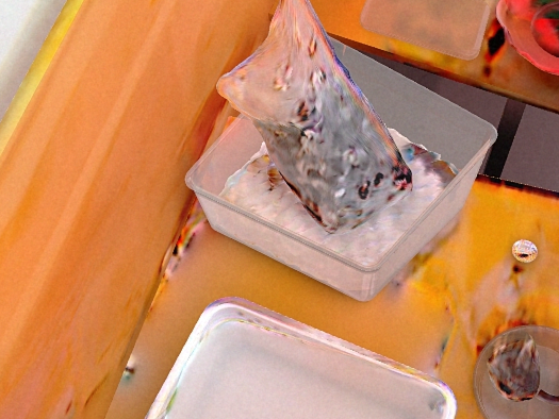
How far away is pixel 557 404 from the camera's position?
1.268 meters

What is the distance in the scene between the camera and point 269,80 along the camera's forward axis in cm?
128.8

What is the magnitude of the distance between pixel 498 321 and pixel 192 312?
0.393m

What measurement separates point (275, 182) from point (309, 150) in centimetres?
8.4

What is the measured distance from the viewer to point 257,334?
128.2 cm

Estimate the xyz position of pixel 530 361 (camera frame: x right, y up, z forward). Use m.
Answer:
(0.311, -0.188, 1.292)

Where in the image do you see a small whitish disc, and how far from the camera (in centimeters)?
(520, 247), 137.7 centimeters

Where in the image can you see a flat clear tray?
(434, 17)

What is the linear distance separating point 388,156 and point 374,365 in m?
0.270

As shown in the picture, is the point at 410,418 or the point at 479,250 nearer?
the point at 410,418

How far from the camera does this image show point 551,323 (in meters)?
1.332

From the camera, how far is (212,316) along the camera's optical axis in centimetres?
124.7

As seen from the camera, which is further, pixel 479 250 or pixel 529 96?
pixel 529 96

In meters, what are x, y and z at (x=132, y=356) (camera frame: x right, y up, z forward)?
(-0.185, -0.186, 1.306)

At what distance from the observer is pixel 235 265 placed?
4.499ft

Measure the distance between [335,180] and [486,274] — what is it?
0.246 m

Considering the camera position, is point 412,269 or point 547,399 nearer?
point 547,399

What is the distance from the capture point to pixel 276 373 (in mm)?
1293

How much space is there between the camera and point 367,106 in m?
1.322
